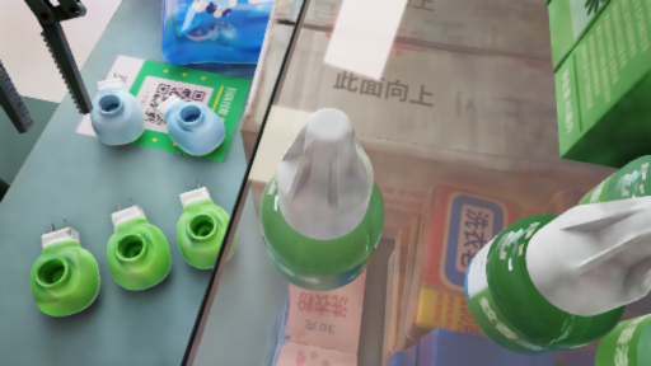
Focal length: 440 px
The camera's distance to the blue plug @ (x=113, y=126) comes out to 46.6 cm.
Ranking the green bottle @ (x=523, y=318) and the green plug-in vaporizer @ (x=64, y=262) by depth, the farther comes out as the green plug-in vaporizer.
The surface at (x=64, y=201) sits 46.2 cm from the camera.
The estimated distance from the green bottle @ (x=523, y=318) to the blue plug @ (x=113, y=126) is 45.2 cm.
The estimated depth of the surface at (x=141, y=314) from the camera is 41.3 cm.
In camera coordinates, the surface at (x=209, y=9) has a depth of 50.7 cm.
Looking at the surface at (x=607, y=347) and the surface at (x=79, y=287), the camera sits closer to the surface at (x=607, y=347).
